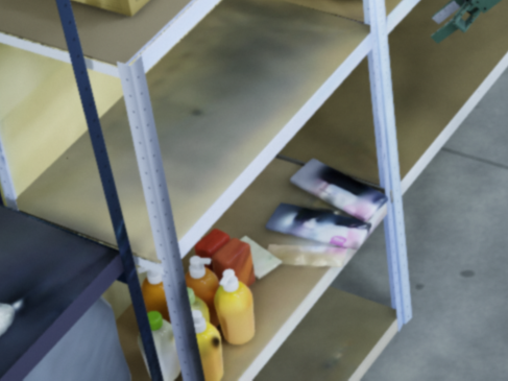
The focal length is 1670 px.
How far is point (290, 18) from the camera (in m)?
3.985
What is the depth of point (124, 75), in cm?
308.0
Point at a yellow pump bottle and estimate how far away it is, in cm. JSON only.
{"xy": [230, 300], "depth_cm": 380.2}
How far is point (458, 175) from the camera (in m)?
5.001
